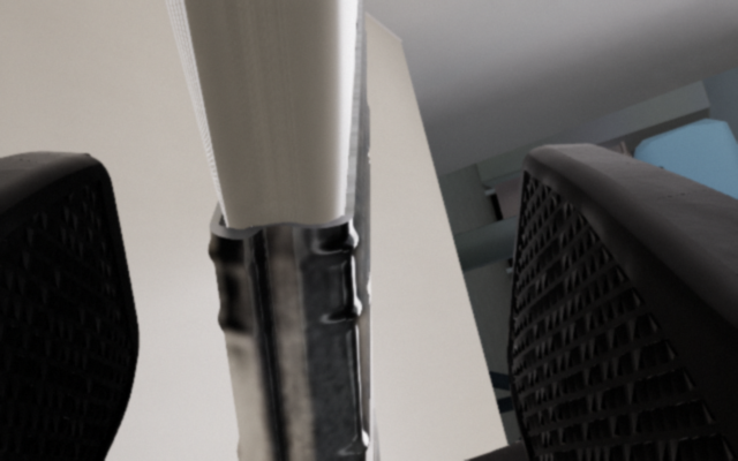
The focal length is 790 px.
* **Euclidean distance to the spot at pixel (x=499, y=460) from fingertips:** 97 mm
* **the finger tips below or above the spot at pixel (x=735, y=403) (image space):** above
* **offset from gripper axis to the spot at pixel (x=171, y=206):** 85 mm left / 117 mm down
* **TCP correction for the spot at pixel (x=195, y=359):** 70 mm left / 168 mm down
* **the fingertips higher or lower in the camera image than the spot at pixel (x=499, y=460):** higher
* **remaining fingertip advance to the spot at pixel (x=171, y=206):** 257 mm
